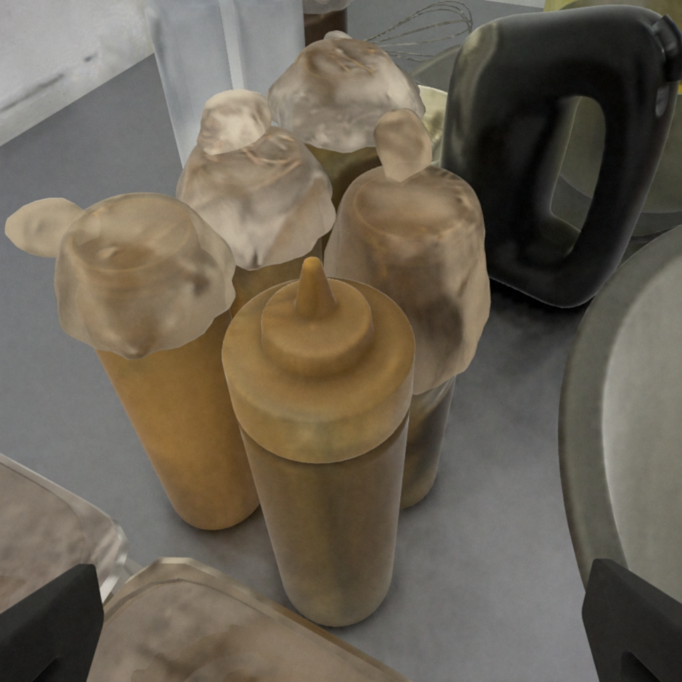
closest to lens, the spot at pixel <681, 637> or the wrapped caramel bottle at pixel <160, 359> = The spot at pixel <681, 637>
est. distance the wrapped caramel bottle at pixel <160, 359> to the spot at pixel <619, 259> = 33.1 cm
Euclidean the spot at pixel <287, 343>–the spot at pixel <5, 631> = 9.0 cm
